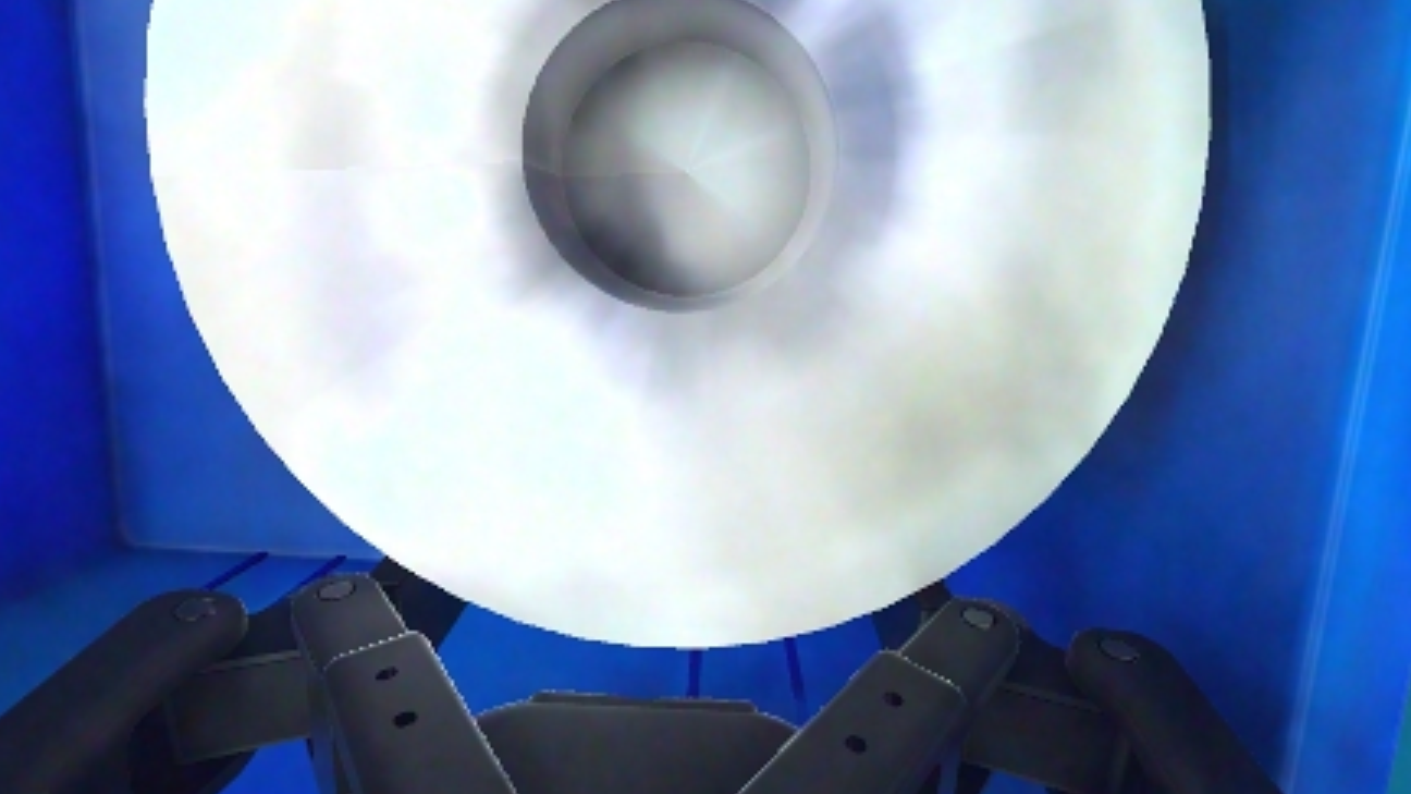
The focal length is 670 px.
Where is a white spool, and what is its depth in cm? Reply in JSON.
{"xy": [700, 53], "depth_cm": 12.1}
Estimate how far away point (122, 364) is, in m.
0.25
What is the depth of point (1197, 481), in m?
0.11
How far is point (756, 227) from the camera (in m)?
0.12
